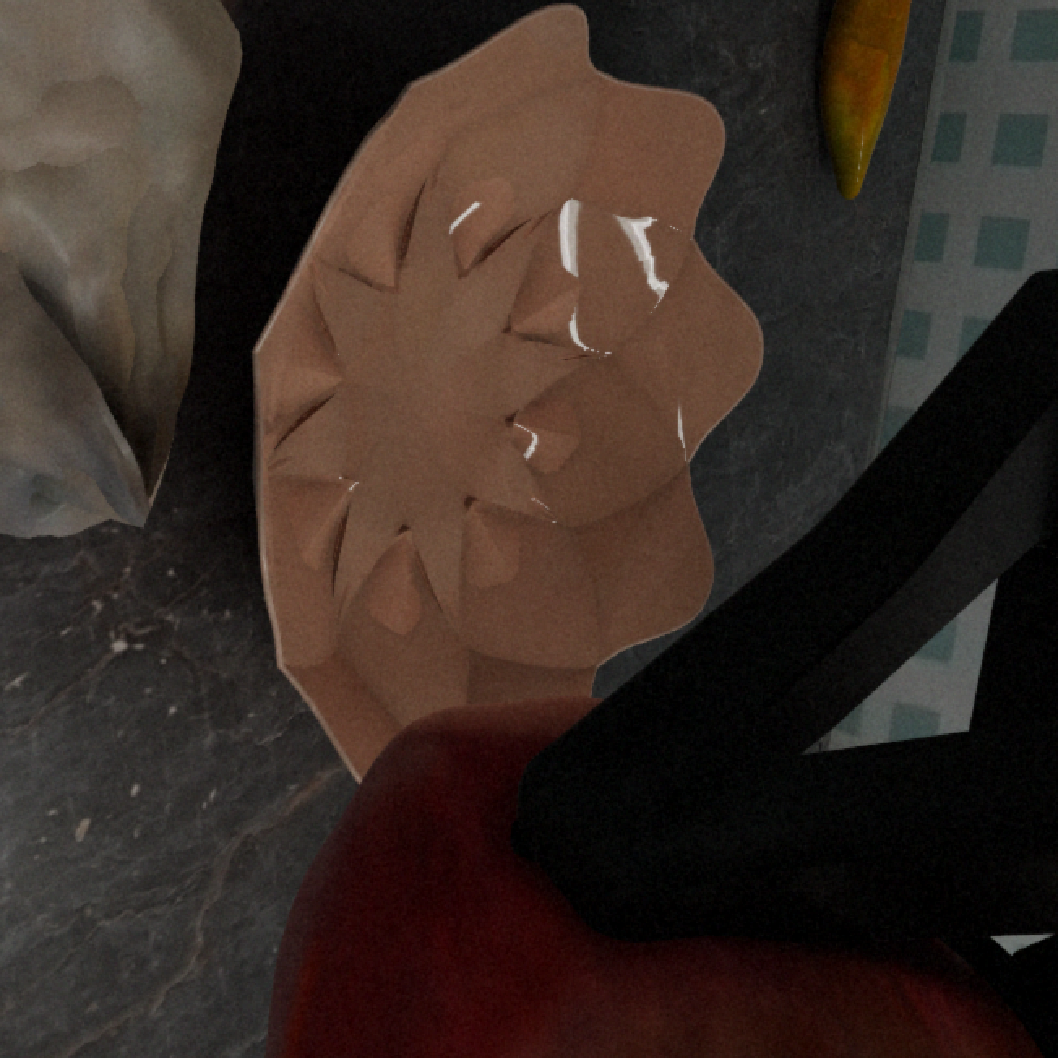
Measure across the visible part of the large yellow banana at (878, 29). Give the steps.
True span: about 3.7 cm
Edge pixels: (832, 14), (905, 39)
Span in the image = sqrt((905 - 832)^2 + (39 - 14)^2) = 77 px
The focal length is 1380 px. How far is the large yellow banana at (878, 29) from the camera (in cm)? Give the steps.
Depth = focal length * true span / span in the image = 1380 * 3.7 / 77 = 66.3 cm
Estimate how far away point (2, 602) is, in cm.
36.6
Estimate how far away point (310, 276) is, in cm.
40.6
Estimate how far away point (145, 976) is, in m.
0.43
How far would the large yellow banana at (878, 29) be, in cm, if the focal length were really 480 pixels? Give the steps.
Depth = focal length * true span / span in the image = 480 * 3.7 / 77 = 23.1 cm
